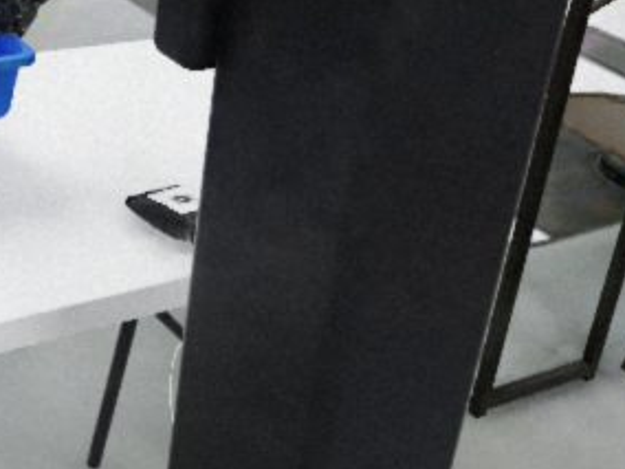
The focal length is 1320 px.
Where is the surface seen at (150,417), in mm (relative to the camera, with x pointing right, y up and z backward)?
(-298, -337, -2420)

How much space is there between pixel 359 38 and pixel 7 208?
2.674ft

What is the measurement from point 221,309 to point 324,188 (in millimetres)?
155

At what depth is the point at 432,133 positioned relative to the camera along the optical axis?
771mm

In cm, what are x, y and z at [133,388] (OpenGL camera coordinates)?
(-34.1, -29.3, -249.0)

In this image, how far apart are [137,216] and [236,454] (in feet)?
2.007

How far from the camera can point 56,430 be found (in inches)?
92.23

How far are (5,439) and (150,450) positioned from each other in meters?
0.256

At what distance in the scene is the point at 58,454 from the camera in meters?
2.284

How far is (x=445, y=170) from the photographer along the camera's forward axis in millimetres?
795

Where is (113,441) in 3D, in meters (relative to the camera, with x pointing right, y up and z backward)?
(-0.356, -0.370, -2.340)

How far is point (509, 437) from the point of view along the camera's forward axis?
253.8cm

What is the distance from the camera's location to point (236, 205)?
861 millimetres

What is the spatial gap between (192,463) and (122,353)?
115.1cm

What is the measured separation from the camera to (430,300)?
2.774ft

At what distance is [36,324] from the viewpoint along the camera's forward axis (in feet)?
4.219

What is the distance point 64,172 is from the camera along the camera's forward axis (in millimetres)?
1557
